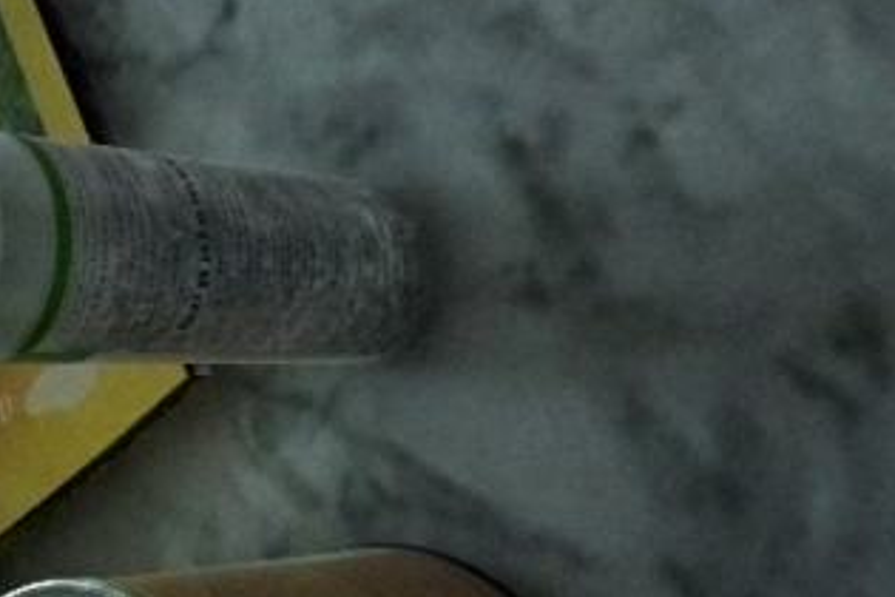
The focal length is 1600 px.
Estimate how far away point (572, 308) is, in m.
0.226
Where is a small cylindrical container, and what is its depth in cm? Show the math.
Position in the image: (259, 288)
Endpoints: (187, 363), (202, 159)
Size in the image = sqrt((202 - 187)^2 + (363 - 159)^2) = 205 px
Real size: about 2.8 cm
Depth = focal length * real size / size in the image = 1600 * 2.8 / 205 = 21.9 cm
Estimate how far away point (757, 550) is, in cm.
20.5
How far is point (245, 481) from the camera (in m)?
0.270
